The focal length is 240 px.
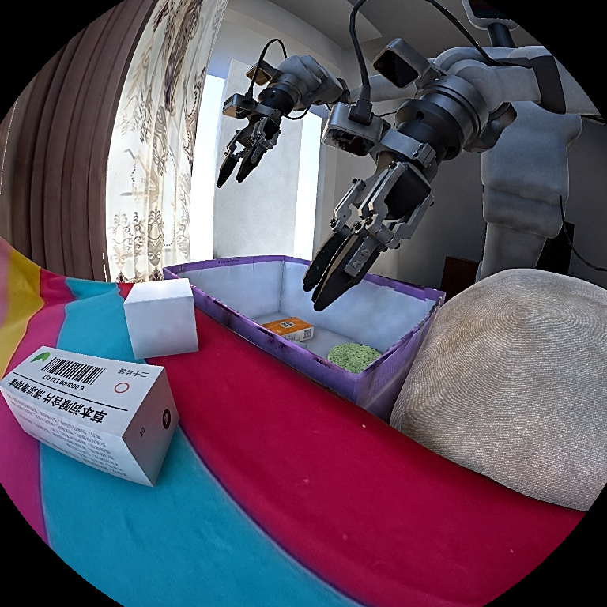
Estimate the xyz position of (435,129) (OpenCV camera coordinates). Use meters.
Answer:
(0.107, -0.141, 0.141)

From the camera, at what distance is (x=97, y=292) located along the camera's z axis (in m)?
0.21

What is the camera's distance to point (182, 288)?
0.433ft

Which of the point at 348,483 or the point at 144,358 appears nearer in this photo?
the point at 348,483

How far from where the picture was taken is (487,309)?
122 mm

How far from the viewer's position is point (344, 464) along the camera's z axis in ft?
0.23

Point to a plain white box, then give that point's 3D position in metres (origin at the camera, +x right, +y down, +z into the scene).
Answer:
(148, 314), at (-0.081, 0.006, 0.110)

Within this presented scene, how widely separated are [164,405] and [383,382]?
12.3 cm

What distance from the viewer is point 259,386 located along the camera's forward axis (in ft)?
0.35

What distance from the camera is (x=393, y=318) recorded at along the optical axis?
0.34m

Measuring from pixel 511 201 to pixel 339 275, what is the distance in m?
0.47

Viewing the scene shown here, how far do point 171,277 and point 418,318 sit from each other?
1.088 ft

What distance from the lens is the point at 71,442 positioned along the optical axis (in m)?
0.04

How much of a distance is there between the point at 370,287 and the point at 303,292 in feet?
0.44

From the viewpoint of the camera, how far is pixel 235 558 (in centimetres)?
3.5

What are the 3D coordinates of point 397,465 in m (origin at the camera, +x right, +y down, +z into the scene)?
(0.033, 0.058, 0.069)

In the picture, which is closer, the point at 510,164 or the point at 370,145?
the point at 370,145

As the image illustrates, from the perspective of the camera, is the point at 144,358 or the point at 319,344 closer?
the point at 144,358
